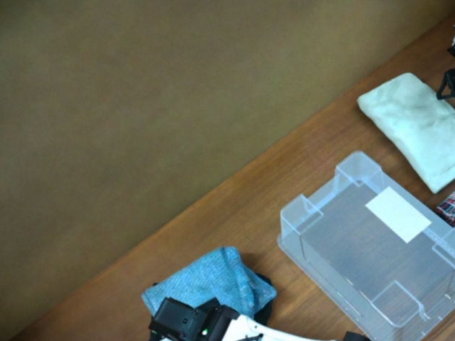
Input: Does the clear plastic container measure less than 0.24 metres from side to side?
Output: nope
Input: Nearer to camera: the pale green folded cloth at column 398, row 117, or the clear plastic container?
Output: clear plastic container
